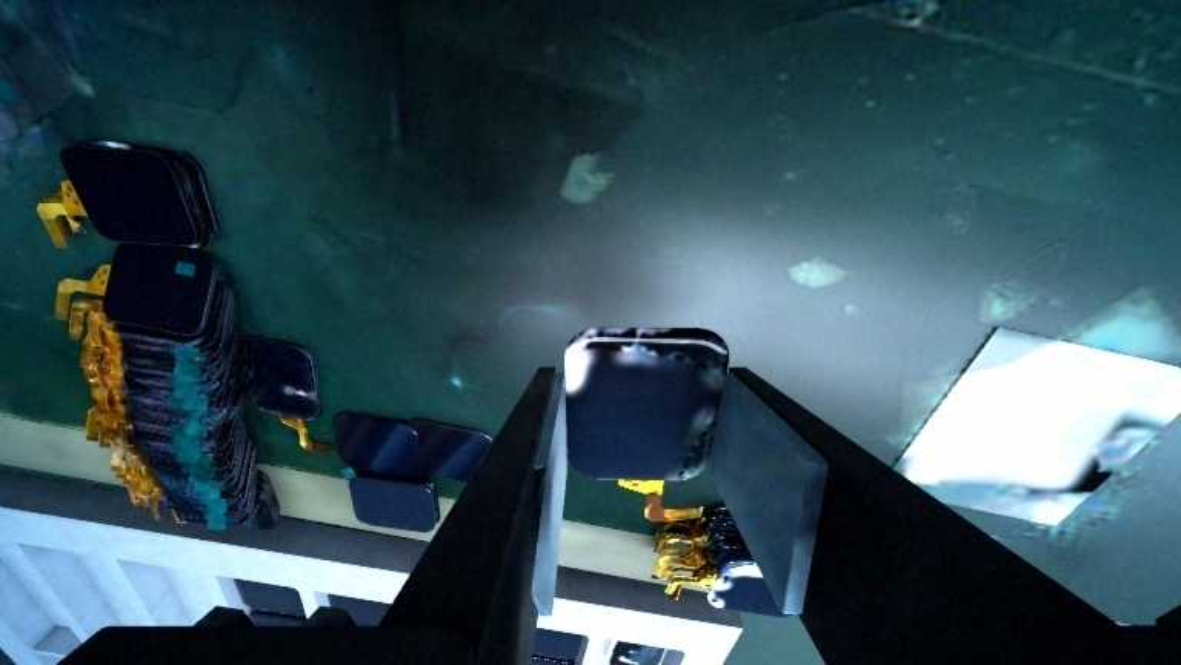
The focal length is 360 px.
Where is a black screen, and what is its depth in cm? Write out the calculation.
Pixel: (180, 287)
Opposite edges: (132, 324), (142, 243)
Apparent size = sqrt((142 - 132)^2 + (324 - 243)^2) = 82 px
Physical size ≈ 3.4 cm
Depth = focal length * physical size / apparent size = 360 * 3.4 / 82 = 14.9 cm
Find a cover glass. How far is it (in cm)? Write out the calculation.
Pixel: (402, 496)
Opposite edges: (350, 494), (435, 513)
Apparent size = sqrt((435 - 350)^2 + (513 - 494)^2) = 87 px
Physical size ≈ 4.7 cm
Depth = focal length * physical size / apparent size = 360 * 4.7 / 87 = 19.4 cm
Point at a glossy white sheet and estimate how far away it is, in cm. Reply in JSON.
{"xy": [1037, 461], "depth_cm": 17.1}
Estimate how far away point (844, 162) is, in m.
0.126
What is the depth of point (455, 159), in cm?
13.4
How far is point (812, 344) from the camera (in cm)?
15.5
